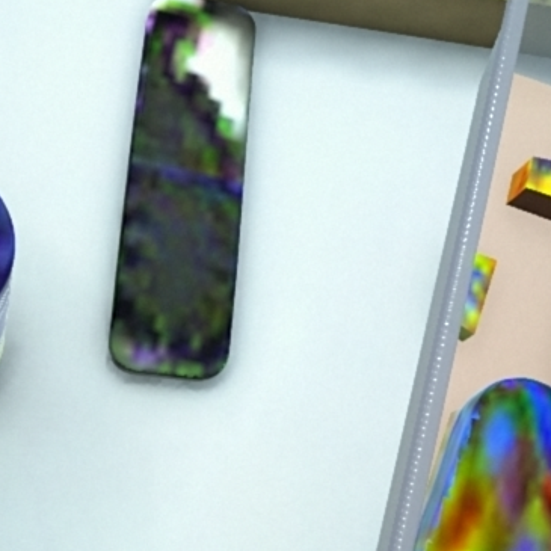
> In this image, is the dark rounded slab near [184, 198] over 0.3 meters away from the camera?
yep
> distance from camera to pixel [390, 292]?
0.550 meters from the camera.
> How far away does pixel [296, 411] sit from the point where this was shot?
0.529 meters from the camera.
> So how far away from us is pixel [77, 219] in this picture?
I'd estimate 0.531 meters.
